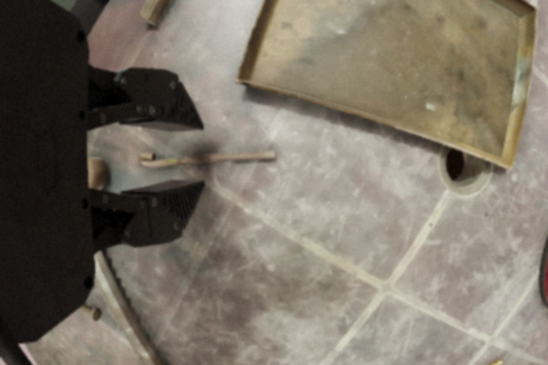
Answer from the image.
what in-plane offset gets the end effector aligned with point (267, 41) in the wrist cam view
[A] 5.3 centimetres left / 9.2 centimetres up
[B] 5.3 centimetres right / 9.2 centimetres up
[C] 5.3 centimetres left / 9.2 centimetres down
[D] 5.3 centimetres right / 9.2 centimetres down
B
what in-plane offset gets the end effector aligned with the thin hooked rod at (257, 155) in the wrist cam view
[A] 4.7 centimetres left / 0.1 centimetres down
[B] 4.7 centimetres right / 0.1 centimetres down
B
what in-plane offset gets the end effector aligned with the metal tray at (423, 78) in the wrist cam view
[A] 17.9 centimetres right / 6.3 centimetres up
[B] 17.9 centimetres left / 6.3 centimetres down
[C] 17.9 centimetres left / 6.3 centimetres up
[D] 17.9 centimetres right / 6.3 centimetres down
A
